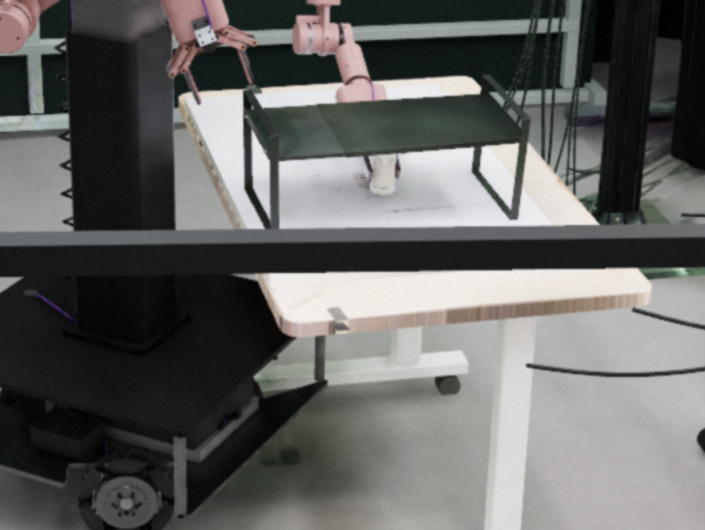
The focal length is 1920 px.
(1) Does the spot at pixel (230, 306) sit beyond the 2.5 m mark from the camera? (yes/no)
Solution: Yes.
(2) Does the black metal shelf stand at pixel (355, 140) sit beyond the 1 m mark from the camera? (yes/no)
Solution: Yes.
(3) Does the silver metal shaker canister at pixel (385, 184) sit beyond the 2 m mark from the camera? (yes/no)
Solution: Yes.
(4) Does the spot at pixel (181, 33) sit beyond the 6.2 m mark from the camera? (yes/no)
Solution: No.
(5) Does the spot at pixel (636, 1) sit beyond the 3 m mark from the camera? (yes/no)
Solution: Yes.
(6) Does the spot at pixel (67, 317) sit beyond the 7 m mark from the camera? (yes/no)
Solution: No.
